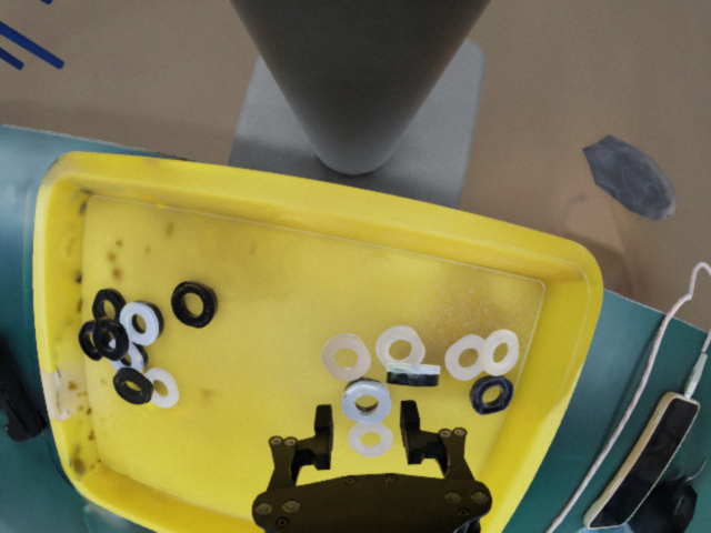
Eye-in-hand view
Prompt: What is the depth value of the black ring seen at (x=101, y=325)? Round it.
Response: 17 cm

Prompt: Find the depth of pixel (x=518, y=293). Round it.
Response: 18 cm

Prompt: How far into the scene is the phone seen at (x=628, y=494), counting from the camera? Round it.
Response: 20 cm

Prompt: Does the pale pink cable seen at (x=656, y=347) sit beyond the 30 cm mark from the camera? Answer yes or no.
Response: No

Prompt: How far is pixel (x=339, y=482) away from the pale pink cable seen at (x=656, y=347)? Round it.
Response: 24 cm

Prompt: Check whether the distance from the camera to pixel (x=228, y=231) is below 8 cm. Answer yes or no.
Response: No

